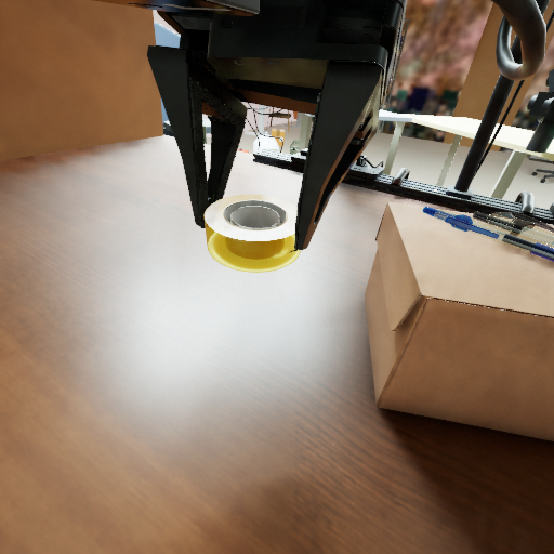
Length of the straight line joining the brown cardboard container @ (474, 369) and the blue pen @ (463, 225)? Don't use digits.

one hundred two millimetres

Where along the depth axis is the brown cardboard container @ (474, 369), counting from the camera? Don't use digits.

one hundred seventy-five millimetres

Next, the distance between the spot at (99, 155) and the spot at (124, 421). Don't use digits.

six hundred eighty-nine millimetres

